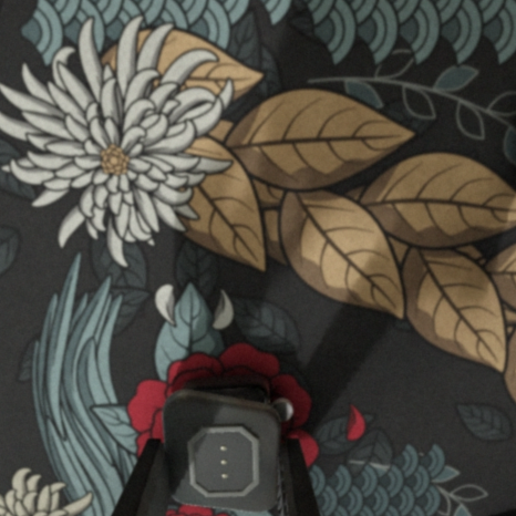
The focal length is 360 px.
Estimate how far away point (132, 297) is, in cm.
12.7
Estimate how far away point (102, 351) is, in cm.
13.1
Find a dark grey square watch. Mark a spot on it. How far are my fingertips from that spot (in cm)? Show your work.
Where the fingertips would meet: at (223, 466), depth ≈ 12.3 cm
Dark grey square watch: at (217, 458), depth ≈ 11.7 cm
Forward = object depth − fingertip depth = 11.7 − 12.3 = -0.6 cm
Right of the fingertips ≈ -0.2 cm
Down from the fingertips ≈ -0.7 cm
Straight-line distance = √(forward² + right² + down²) = √((-0.6)² + (-0.2)² + (-0.7)²) = 0.9 cm
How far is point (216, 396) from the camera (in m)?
0.116
